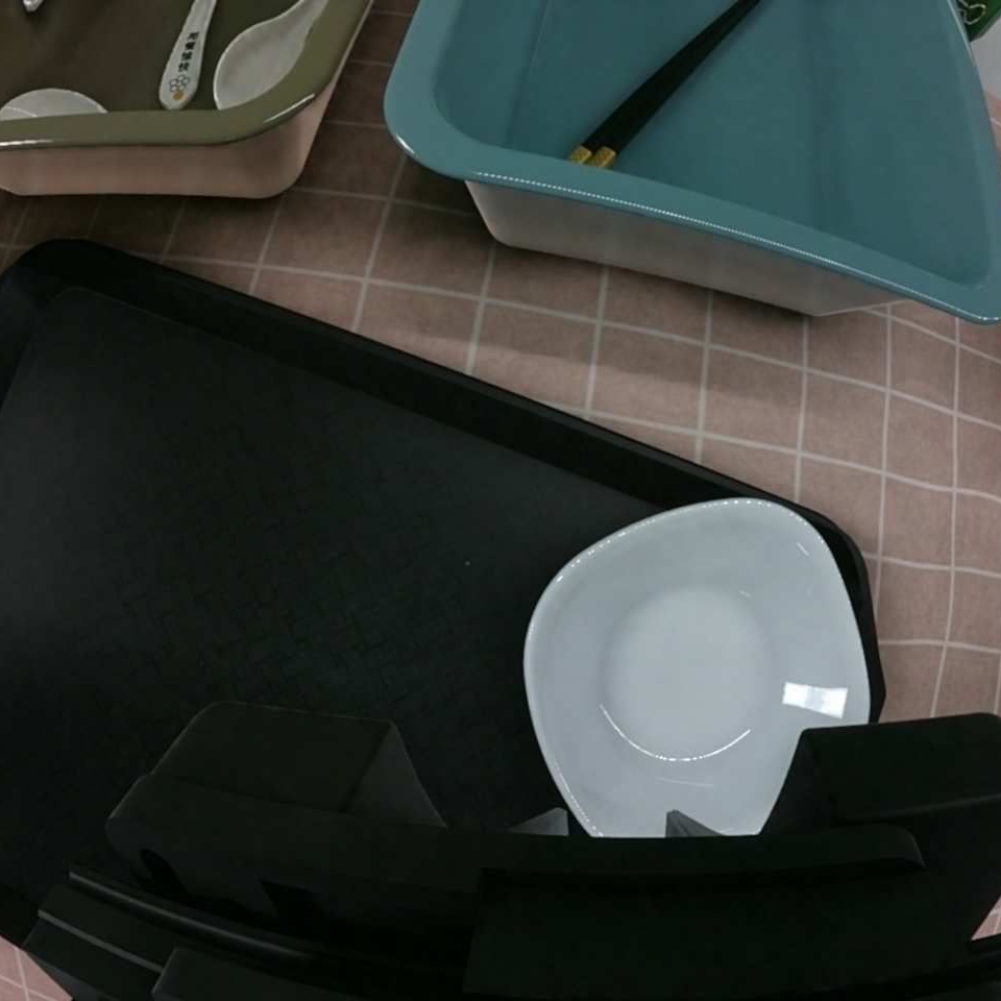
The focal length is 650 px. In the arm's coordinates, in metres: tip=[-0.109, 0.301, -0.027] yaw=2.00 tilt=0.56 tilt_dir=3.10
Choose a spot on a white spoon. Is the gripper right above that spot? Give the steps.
White spoon: at (191, 45)
Spot straight below the gripper: (568, 753)
Offset right in the image: about -0.191 m
Offset up in the image: about 0.305 m
Image right, in the arm's axes = (cos(yaw), sin(yaw)) = (cos(2.00), sin(2.00)) = (-0.416, 0.909)
Image up, in the arm's axes = (-sin(yaw), cos(yaw)) = (-0.909, -0.416)
Move = offset right * image right + offset up * image up = -0.191 * (-0.416, 0.909) + 0.305 * (-0.909, -0.416) = (-0.198, -0.300) m
Goal = tip + move = (-0.109, 0.301) + (-0.198, -0.300) = (-0.307, 0.001) m
Distance to move = sqrt((-0.198)^2 + (-0.300)^2) = 0.359 m
Lined up (within 0.02 m)? 0.359 >= 0.02, so no
